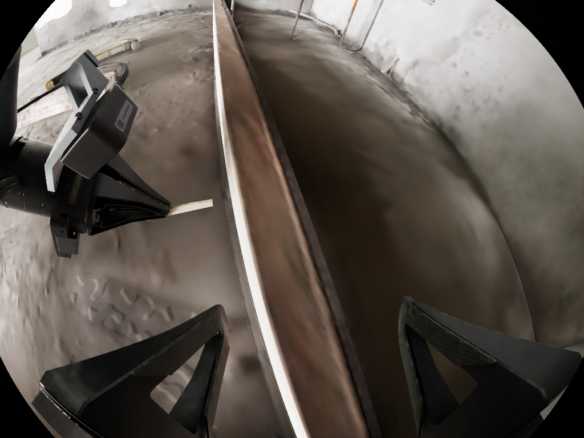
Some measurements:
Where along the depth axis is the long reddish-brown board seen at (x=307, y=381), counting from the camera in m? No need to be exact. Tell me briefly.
The depth is 0.09 m.
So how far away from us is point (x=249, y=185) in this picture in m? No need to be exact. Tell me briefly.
I'd estimate 0.14 m.
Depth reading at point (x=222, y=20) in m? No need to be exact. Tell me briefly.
Approximately 0.36 m.
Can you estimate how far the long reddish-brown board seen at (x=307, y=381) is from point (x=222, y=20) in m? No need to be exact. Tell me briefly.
~0.64 m
